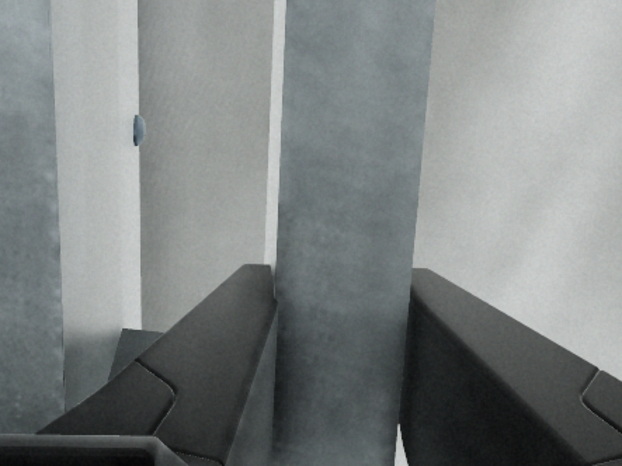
Q: I'd like the distance from the camera to the spot at pixel (615, 23). Give it in cm. Format: JSON
A: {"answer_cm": 17.7}
Q: How far away does the spot at pixel (385, 295) sit from the point where this was shot? Give it in cm. Format: JSON
A: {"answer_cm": 9.8}
Q: Let me check the distance from the spot at pixel (531, 383) to the spot at pixel (615, 23). Give it in cm. Format: JSON
A: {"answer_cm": 12.0}
